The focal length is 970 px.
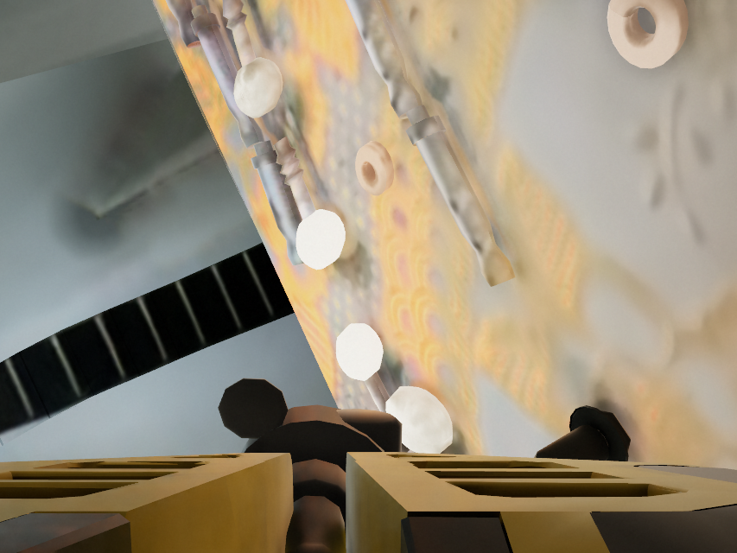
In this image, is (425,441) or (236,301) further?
(236,301)

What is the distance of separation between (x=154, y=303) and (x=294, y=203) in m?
0.395

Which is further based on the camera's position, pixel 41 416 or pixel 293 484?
pixel 41 416

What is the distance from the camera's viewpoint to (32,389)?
0.609 m

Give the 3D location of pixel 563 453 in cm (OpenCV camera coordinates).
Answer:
(3.5, 3.1, 17.2)

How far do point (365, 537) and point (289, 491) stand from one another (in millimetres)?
32

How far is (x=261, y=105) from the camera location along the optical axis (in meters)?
0.236

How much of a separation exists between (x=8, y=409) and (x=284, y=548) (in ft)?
1.844

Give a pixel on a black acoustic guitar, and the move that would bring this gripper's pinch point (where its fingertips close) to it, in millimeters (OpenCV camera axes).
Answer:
(50,364), offset (-197, 31, 513)

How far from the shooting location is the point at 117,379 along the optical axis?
0.620 metres

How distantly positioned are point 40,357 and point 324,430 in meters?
0.541

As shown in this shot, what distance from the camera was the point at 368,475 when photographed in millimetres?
60

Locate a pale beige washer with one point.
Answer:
(625, 16)

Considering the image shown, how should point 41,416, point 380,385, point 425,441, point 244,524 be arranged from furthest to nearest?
point 41,416, point 380,385, point 425,441, point 244,524

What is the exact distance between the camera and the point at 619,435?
0.174 metres

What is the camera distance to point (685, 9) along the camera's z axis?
0.134 meters

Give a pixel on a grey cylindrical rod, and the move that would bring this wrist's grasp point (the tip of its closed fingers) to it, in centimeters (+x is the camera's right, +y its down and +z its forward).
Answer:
(222, 69), offset (-3.3, -7.8, 15.4)

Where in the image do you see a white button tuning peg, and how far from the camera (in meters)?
[315,238], 0.236 meters

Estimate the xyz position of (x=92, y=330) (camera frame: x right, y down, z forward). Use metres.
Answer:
(-0.177, 0.035, 0.619)

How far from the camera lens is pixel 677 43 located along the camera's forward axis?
0.135m

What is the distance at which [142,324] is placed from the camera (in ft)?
2.054
